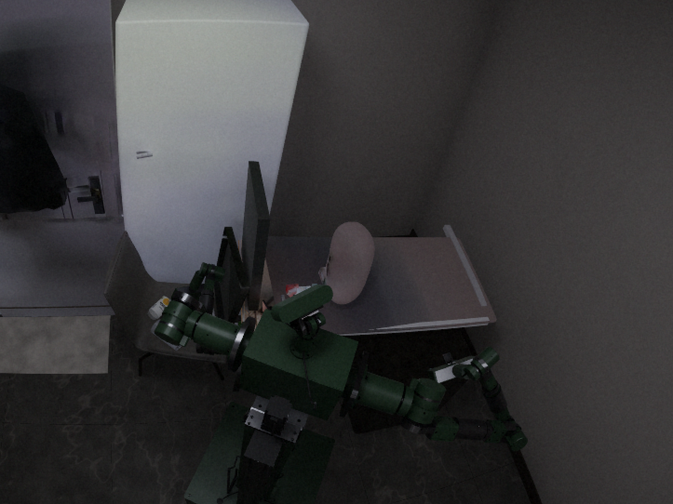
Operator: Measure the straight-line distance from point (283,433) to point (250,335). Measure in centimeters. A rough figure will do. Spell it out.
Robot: twenty-eight centimetres
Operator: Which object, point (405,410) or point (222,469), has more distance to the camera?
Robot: point (222,469)
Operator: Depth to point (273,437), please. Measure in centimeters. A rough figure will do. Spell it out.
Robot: one hundred nine centimetres
